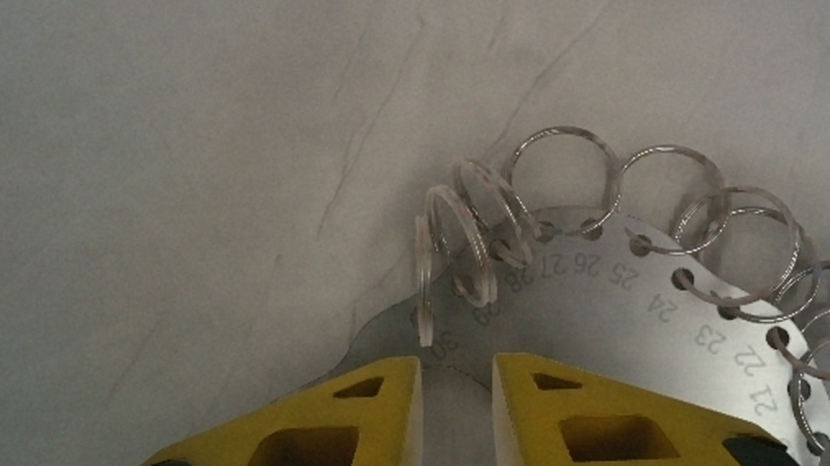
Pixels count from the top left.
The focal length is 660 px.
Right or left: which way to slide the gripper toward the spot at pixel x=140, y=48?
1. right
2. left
2. left
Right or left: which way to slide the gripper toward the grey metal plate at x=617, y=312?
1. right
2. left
1. right
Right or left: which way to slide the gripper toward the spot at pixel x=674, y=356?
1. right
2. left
1. right
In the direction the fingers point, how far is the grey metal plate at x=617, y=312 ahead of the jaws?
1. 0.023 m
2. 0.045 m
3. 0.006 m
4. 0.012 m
1. 0.023 m
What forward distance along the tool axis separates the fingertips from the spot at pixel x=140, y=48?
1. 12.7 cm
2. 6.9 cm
2. 6.9 cm
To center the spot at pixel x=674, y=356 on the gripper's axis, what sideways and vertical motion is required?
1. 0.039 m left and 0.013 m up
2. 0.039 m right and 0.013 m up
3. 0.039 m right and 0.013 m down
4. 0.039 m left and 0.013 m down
3. 0.039 m right and 0.013 m down
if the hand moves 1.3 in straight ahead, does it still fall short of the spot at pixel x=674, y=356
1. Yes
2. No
2. No
